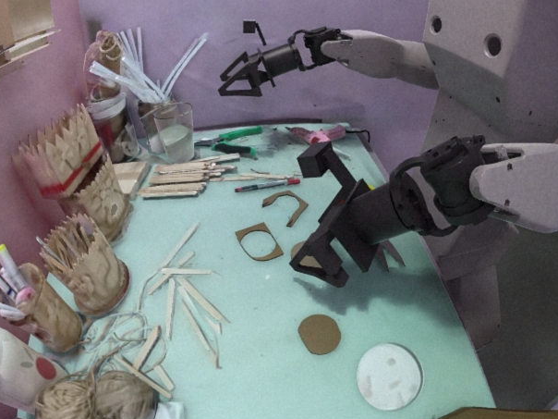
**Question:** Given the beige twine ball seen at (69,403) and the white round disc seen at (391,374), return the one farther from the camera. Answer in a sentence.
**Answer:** The farther one is the white round disc.

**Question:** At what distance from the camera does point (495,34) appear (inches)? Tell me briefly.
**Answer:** 8.4 inches or so.

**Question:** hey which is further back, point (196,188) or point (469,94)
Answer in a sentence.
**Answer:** Point (196,188), it's more distant.

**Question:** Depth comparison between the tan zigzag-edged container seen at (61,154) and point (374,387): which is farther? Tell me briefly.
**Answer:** Farther: the tan zigzag-edged container seen at (61,154)

